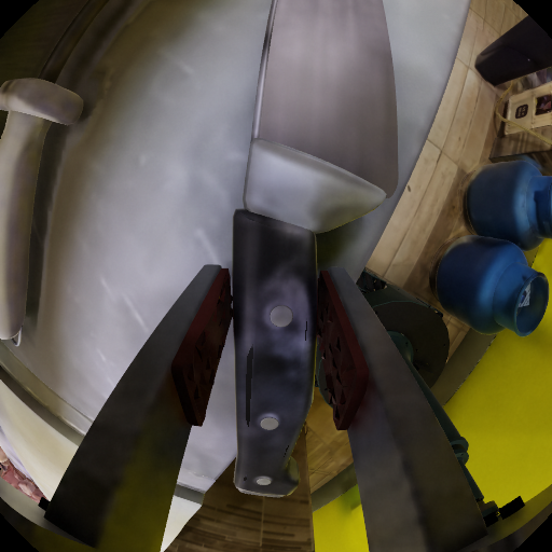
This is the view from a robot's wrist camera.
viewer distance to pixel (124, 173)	8.1 centimeters
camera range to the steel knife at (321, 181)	5.8 centimeters
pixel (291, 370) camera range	6.6 centimeters
